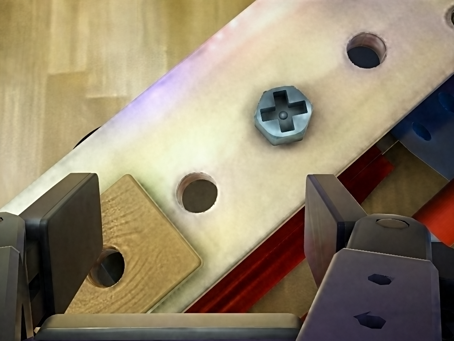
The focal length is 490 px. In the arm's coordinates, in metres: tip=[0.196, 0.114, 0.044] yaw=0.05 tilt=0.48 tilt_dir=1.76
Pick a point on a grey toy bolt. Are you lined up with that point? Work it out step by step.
Grey toy bolt: at (278, 124)
Going straight down, the gripper lands at: (216, 226)
Offset right in the picture ≈ 0.022 m
Offset up in the picture ≈ 0.033 m
Picture right, in the arm's axes = (cos(yaw), sin(yaw)) = (cos(0.05), sin(0.05)) = (0.999, 0.050)
Picture up, in the arm's axes = (-sin(yaw), cos(yaw)) = (-0.050, 0.999)
Move = offset right × picture right + offset up × picture up = 0.022 × (0.999, 0.050) + 0.033 × (-0.050, 0.999) = (0.020, 0.034) m
New position = tip + move = (0.196, 0.114) + (0.020, 0.034) = (0.216, 0.148) m
Length of the move = √(0.020² + 0.034²) = 0.039 m
Lined up (within 0.02 m)? 0.039 ≥ 0.02, so no
